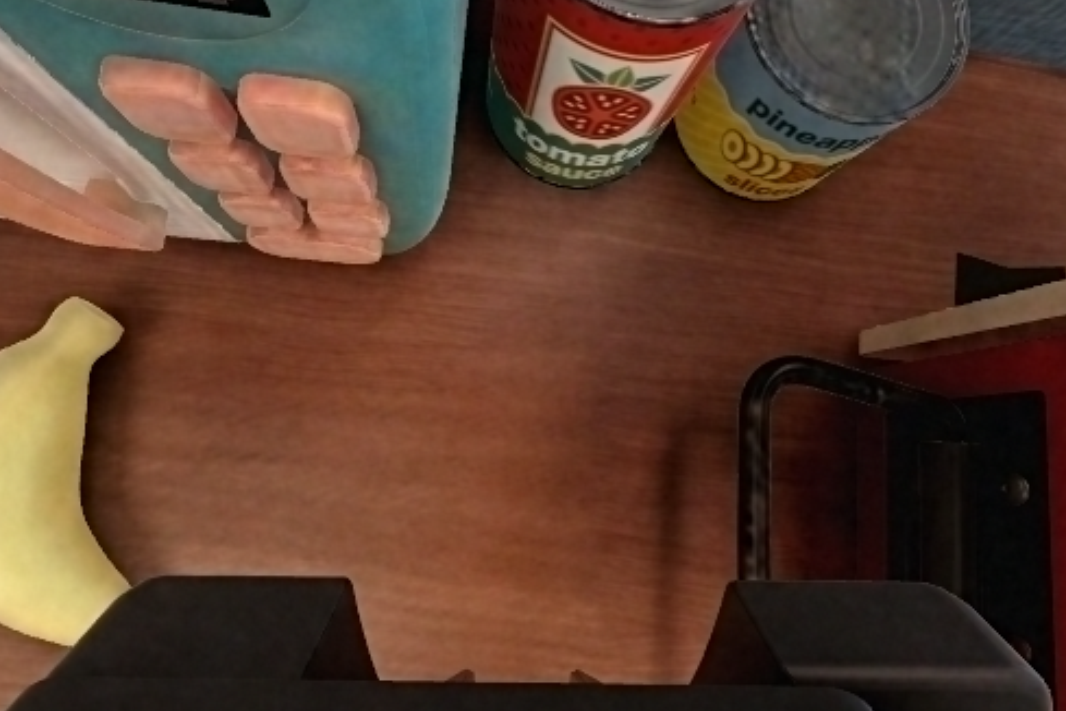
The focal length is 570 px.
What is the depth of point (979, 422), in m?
0.148
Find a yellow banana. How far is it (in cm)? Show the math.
Location: (7, 546)
Edge pixels: (21, 342), (28, 634)
Span in the image = √((28 - 21)² + (634 - 342)²) = 292 px
Physical span ≈ 7.6 cm
Depth = focal length × physical span / span in the image = 570 × 7.6 / 292 = 14.8 cm
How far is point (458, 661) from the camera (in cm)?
17.7
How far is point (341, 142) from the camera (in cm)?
9.8
